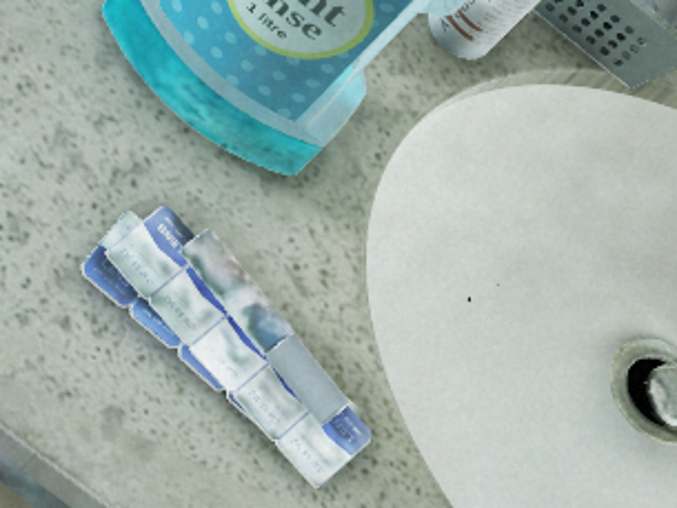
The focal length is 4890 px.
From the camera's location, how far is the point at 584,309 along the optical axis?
2.567 meters

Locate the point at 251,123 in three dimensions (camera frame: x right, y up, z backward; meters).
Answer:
(-0.040, 0.061, -2.276)

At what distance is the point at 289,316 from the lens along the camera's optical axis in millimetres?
2272

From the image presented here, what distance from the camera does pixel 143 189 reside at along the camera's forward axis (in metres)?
2.265

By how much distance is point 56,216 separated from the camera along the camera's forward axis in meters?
2.233

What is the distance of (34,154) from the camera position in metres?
2.244

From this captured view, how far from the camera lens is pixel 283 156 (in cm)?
229.2

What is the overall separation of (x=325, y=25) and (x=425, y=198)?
28.5 cm

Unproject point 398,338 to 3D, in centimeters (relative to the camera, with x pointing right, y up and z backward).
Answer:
(3.0, -4.2, -246.1)

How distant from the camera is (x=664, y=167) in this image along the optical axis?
8.277ft

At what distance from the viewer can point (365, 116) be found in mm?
2353

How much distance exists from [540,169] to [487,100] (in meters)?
0.087

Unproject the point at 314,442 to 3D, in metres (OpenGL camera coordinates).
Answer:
(-0.011, -0.086, -2.229)

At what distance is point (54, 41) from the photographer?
2.281 metres
